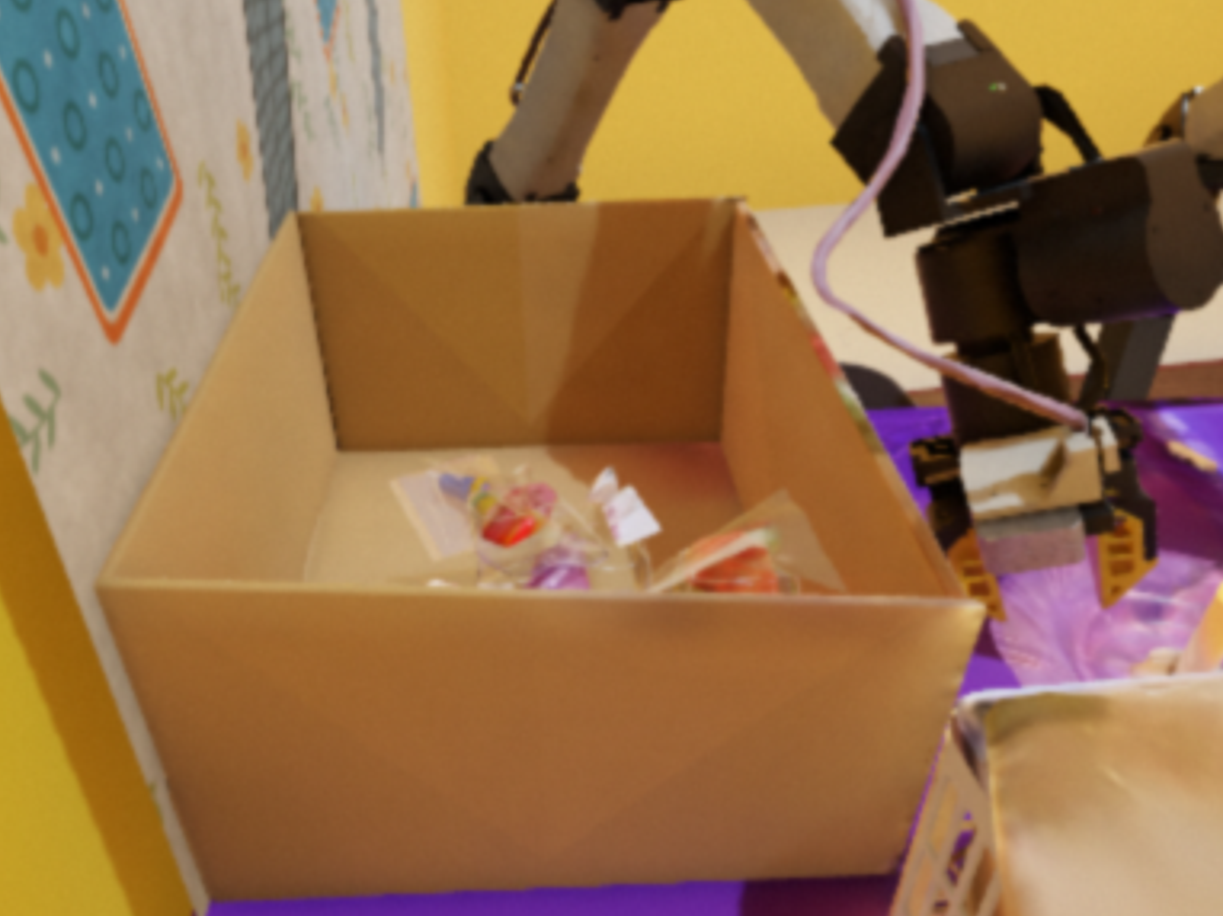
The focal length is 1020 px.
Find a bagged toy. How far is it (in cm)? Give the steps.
Pixel: (542, 533)
Endpoints: (474, 546), (544, 483)
Span in pixels = sqrt((544 - 474)**2 + (546 - 483)**2) = 94 px
Actual span ~ 5.0 cm
Depth = focal length * actual span / span in pixels = 1020 * 5.0 / 94 = 54.3 cm
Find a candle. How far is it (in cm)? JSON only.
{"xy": [1202, 658], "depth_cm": 51.5}
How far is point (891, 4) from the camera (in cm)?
49.7
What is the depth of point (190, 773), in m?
0.414
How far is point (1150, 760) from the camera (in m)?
0.331
